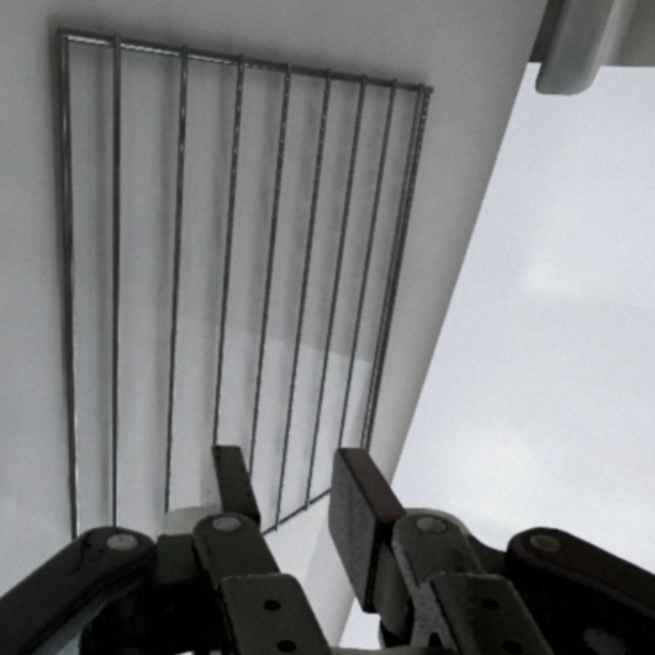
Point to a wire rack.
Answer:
[64, 63]

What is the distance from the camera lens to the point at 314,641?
0.087 metres

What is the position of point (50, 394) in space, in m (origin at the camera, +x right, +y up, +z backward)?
(-0.081, -0.020, -0.207)

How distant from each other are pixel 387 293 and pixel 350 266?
38 millimetres

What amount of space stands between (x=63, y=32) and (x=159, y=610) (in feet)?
0.479

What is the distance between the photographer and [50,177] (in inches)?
7.76

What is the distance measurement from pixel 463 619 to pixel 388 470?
379 millimetres

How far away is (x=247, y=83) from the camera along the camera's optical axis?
0.267 m

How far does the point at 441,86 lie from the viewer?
40.9 centimetres

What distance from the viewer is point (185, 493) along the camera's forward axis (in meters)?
0.278

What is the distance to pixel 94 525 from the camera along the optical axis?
0.764 feet

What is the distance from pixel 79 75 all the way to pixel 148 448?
0.118 meters

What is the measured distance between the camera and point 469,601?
0.328 ft

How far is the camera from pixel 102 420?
22.9cm

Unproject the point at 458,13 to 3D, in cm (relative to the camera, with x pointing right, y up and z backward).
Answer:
(5.7, 14.2, -40.8)
